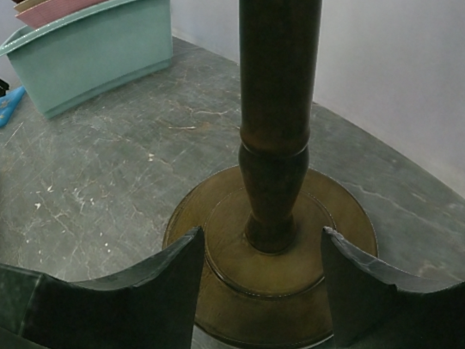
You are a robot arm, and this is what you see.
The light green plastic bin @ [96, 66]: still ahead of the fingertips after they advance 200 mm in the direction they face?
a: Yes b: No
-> a: Yes
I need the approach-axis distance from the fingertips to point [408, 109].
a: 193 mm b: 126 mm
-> a: 193 mm
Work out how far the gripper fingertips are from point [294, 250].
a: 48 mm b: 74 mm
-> a: 48 mm
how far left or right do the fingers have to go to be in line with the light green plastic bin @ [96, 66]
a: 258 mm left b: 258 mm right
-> a: 258 mm left
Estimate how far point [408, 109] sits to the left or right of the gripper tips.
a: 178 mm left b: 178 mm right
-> b: 178 mm right
